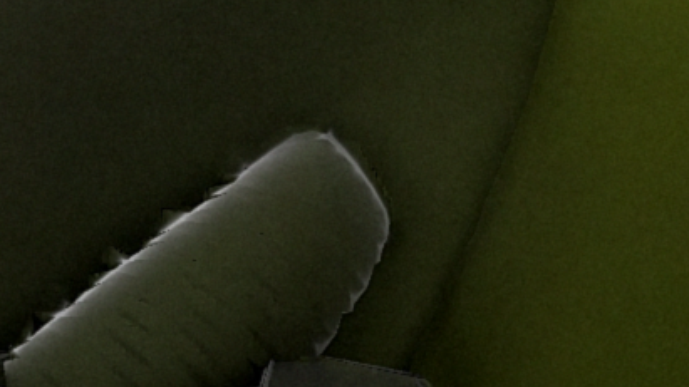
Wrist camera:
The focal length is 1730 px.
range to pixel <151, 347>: 86 mm
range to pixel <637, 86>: 101 mm
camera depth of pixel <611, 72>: 103 mm
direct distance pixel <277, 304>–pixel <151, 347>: 7 mm
